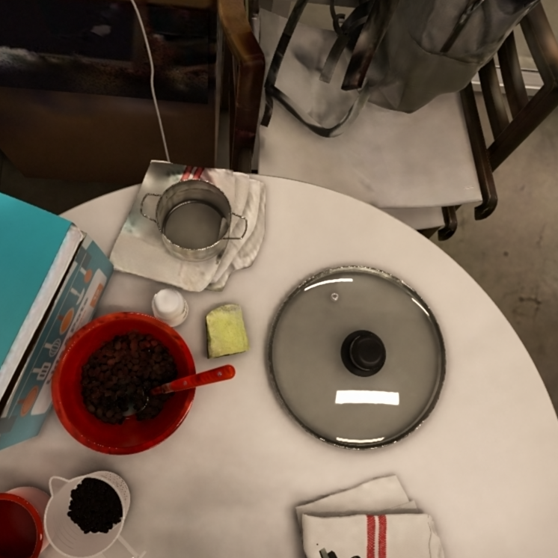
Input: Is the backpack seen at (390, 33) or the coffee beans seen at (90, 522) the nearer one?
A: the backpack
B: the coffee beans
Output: B
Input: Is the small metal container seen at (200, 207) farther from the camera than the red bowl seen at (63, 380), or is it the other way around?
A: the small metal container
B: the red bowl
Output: A
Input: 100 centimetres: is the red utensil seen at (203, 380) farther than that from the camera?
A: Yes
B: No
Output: B
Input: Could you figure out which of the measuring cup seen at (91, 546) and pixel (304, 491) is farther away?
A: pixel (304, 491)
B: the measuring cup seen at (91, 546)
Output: A
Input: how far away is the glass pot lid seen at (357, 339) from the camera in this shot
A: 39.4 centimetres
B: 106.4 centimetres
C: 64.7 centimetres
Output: C
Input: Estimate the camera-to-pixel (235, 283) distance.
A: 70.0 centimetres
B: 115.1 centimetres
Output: A
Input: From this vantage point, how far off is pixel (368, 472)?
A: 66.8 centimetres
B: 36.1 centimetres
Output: A
